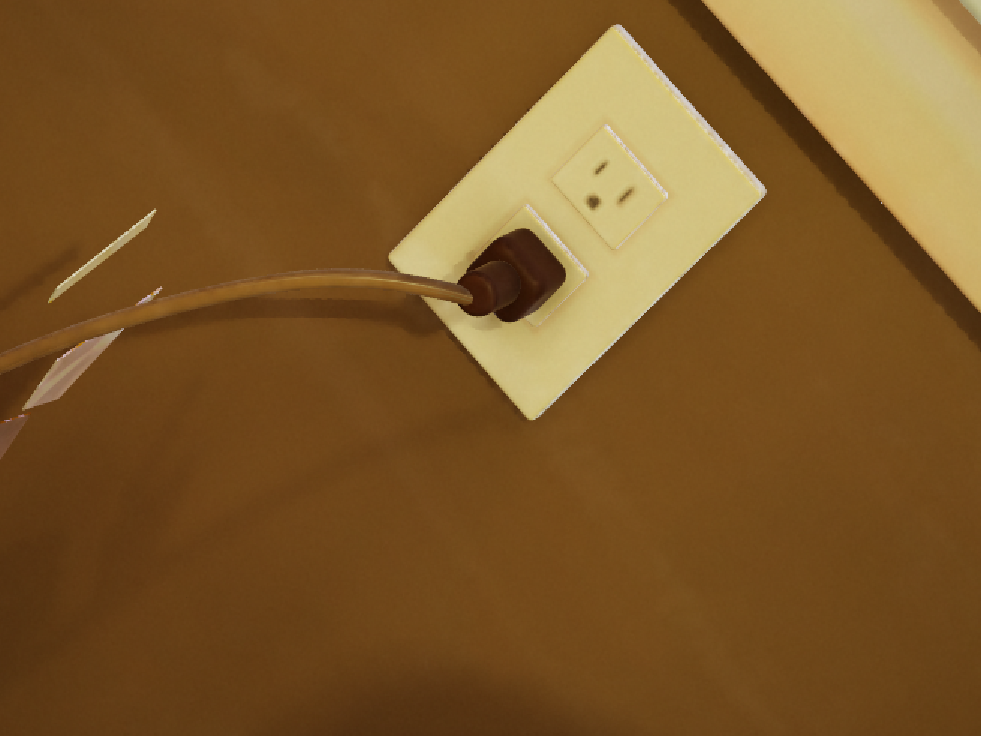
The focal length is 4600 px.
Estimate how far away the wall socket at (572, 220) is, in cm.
152.0
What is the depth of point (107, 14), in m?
1.571
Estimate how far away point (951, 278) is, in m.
1.437
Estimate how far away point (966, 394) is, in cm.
146.6
